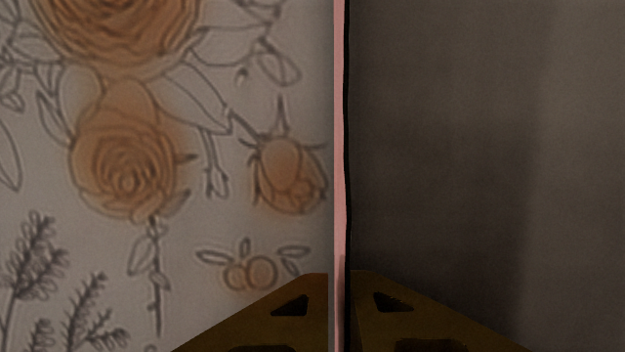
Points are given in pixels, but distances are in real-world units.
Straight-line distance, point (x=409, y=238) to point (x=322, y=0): 5 cm.
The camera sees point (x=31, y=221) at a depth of 13 cm.
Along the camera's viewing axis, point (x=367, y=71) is 10 cm out.
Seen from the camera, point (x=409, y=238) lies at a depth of 11 cm.
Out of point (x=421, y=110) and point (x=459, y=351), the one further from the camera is point (x=421, y=110).
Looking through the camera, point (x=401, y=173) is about 11 cm away.
